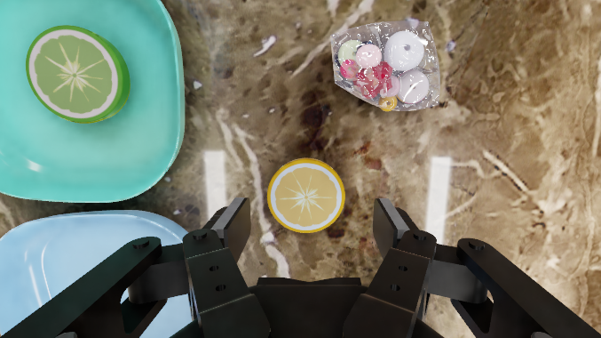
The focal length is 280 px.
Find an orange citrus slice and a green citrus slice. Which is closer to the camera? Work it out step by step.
Orange citrus slice: pixel (304, 190), depth ≈ 17.8 cm
Green citrus slice: pixel (83, 65), depth ≈ 14.8 cm
Compare the depths: 14.8 < 17.8
Closer: green citrus slice
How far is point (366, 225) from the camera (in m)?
0.193
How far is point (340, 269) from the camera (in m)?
0.199
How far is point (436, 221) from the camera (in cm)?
19.3
